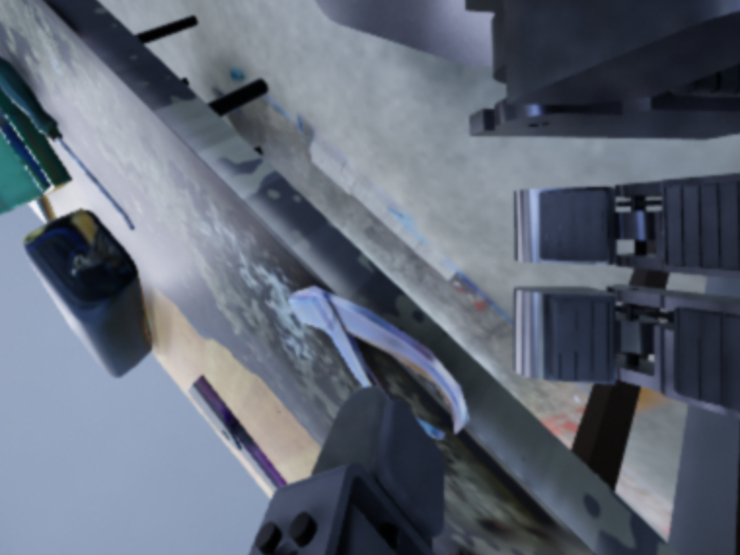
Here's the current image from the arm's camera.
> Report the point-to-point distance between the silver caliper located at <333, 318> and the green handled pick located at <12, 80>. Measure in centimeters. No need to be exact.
27 cm.
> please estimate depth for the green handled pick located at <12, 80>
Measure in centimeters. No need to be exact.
23 cm.
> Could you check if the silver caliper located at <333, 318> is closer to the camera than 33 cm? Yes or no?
Yes.
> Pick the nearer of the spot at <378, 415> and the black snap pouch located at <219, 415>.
The spot at <378, 415>.
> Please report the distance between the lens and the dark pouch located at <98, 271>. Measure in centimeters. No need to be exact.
30 cm.
